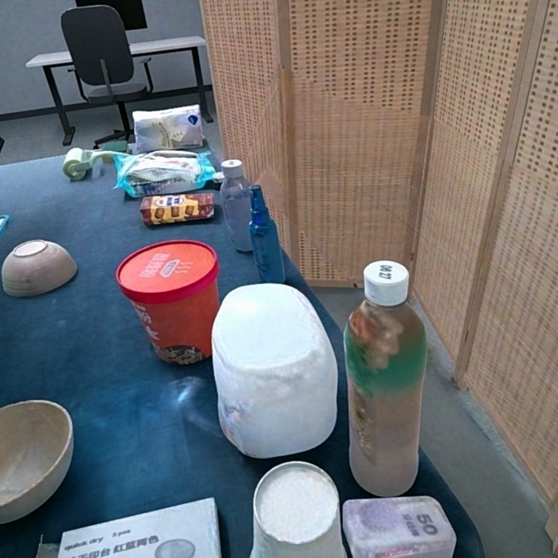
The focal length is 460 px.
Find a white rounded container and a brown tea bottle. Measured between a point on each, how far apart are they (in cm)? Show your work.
White rounded container: at (277, 324), depth ≈ 41.8 cm
Brown tea bottle: at (394, 362), depth ≈ 31.5 cm
Gap across the image ≈ 8.2 cm
Depth gap = 41.8 − 31.5 = 10.3 cm
Total distance = √(gap across the image² + depth gap²) = √(8.2² + 10.3²) = 13.2 cm
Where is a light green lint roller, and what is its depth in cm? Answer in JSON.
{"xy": [79, 166], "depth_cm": 115.4}
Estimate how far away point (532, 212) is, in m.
1.021
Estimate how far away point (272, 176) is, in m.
1.810
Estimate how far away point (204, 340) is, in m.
0.554
